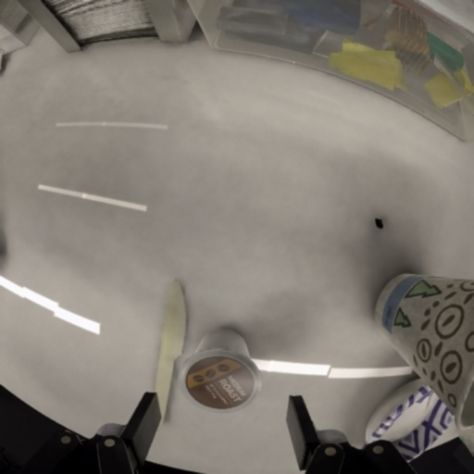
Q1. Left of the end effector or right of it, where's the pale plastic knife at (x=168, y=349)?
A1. left

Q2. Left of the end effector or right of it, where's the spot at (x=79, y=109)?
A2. left

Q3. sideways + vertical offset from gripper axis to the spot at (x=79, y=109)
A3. left: 13.3 cm, then up: 20.3 cm

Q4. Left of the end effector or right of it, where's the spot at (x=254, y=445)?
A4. right

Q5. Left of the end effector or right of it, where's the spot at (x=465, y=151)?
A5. right

